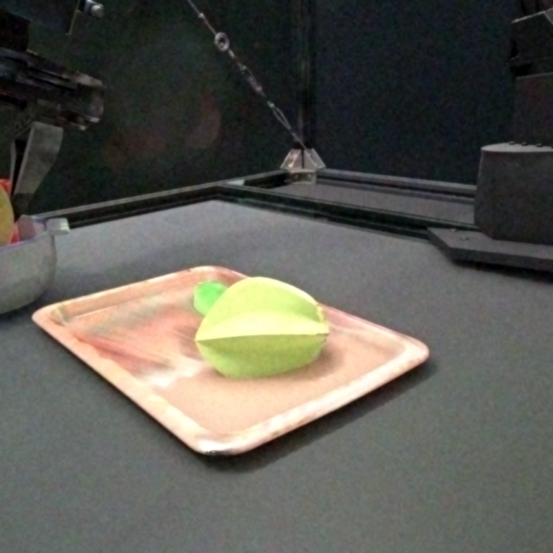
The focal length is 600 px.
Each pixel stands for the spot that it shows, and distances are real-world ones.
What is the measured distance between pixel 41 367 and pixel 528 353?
277mm

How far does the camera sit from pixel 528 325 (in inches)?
14.88

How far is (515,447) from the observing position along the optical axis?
0.257 meters

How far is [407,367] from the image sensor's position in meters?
0.308

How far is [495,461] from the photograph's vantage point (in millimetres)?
248

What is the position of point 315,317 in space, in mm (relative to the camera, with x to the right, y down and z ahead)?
(21, 23, 332)

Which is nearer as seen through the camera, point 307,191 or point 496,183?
point 496,183

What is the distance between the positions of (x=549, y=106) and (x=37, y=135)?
0.393m

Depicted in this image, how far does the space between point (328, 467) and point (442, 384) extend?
9.2cm

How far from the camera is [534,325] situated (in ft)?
1.236

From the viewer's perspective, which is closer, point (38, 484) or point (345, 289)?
point (38, 484)

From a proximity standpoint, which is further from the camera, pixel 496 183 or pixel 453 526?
pixel 496 183

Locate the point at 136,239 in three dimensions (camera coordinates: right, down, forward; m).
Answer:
(-0.142, -0.038, 0.608)

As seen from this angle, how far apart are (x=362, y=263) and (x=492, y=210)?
0.380 ft

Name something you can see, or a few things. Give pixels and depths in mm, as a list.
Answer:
- green star fruit (250, 340): 308 mm
- pink tray (129, 355): 349 mm

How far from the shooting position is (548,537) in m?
0.208

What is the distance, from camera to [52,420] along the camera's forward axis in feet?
0.946

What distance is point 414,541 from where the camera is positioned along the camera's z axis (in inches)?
8.18
